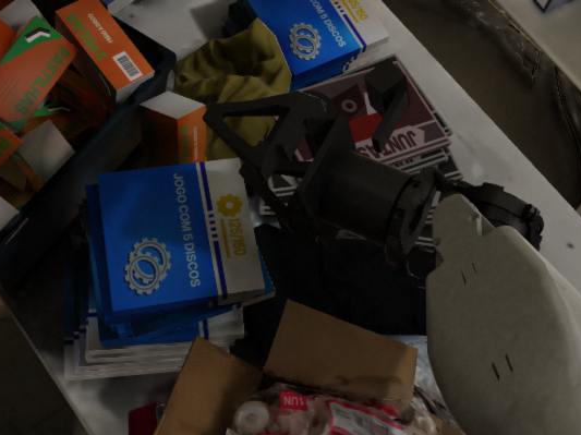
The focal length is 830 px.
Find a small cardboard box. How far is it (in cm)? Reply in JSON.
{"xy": [331, 348], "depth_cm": 63.5}
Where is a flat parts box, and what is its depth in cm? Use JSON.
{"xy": [180, 218], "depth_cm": 70.8}
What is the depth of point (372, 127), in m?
0.878
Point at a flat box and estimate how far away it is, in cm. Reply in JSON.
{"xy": [100, 359], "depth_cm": 74.5}
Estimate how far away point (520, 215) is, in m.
0.558
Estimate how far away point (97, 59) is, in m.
0.806
